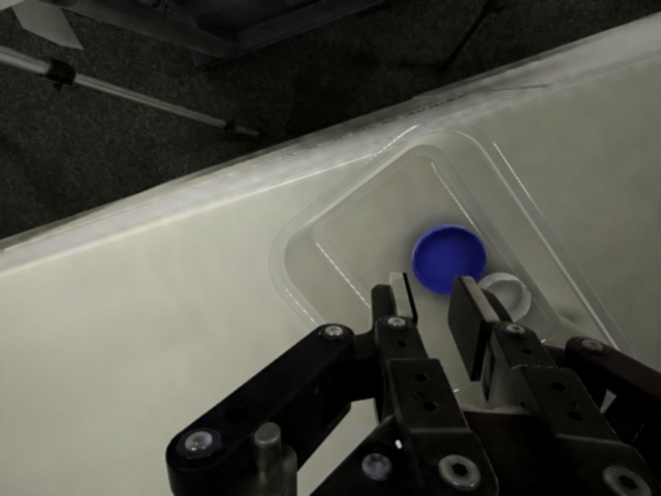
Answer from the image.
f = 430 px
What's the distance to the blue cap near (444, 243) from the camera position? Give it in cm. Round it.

24 cm

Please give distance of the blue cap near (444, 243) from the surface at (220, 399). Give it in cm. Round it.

18 cm

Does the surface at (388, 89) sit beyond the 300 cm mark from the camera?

No

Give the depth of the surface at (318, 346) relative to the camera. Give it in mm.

111 mm

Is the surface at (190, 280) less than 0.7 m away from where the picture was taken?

Yes

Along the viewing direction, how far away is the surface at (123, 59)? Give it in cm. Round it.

107 cm

